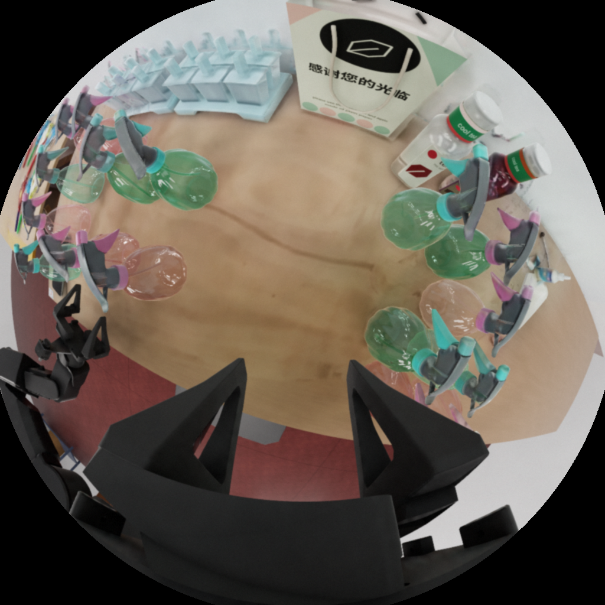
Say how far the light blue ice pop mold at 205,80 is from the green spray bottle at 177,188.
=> Approximately 19.8 centimetres.
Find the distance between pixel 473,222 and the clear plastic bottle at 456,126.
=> Approximately 10.9 centimetres.
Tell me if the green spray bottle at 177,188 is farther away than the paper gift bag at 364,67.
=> Yes.
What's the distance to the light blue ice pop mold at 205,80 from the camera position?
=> Approximately 18.0 centimetres.
